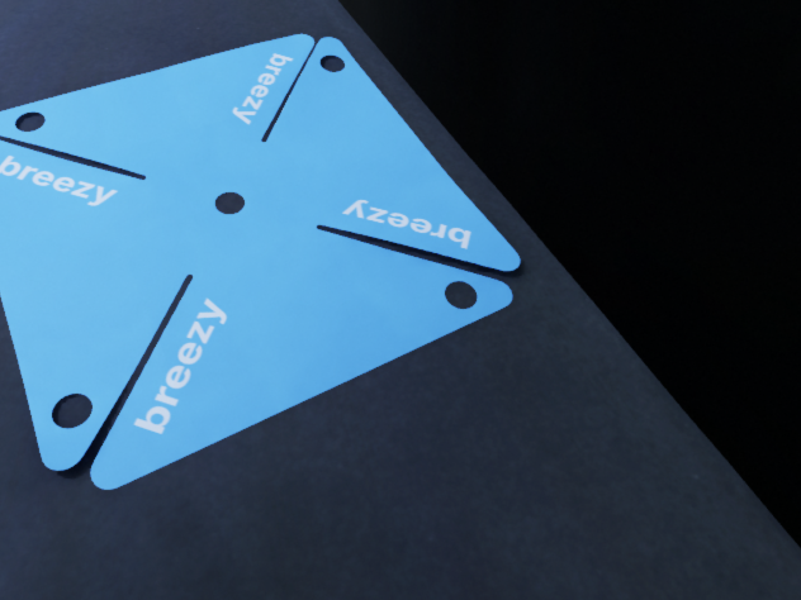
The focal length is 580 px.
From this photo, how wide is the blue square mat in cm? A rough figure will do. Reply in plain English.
21 centimetres, roughly.
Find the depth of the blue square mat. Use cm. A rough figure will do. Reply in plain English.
Around 25 centimetres.
